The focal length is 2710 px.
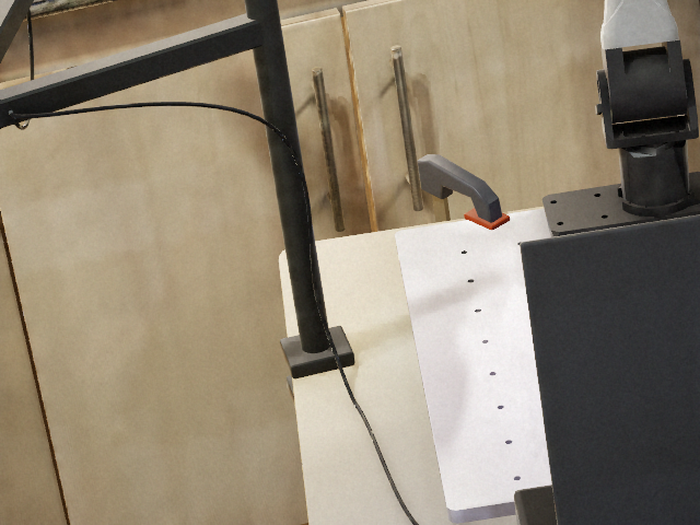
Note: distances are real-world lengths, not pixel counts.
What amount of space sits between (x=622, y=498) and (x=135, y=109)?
4.001 feet

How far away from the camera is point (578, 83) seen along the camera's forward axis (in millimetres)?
3044

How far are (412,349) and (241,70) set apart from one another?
28.03 inches

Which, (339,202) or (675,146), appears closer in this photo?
(675,146)

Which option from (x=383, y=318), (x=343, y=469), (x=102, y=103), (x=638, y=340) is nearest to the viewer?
(x=638, y=340)

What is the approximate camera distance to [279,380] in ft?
10.289

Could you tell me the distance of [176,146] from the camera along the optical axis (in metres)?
2.963

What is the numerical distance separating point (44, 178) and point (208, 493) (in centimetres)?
46.7

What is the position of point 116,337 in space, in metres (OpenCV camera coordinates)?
(-0.263, 0.084, 3.057)

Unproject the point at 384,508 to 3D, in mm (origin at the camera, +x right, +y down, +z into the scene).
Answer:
(27, 191, 2114)

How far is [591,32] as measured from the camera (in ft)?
9.898

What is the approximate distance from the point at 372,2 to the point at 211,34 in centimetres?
83.5

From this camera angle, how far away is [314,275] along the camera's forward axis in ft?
7.369

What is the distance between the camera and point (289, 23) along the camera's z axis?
2931 millimetres

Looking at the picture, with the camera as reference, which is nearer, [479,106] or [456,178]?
[456,178]

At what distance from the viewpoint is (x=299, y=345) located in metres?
2.311

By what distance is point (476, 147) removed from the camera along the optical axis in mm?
3051

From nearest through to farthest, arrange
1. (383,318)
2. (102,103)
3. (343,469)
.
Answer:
1. (343,469)
2. (383,318)
3. (102,103)

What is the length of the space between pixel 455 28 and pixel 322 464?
0.911 meters

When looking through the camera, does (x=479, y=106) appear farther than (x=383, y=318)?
Yes

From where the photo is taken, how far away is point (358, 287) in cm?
240.8

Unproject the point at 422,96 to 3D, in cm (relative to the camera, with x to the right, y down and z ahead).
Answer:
(8.1, -18.4, 300.5)

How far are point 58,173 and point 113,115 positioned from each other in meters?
0.088
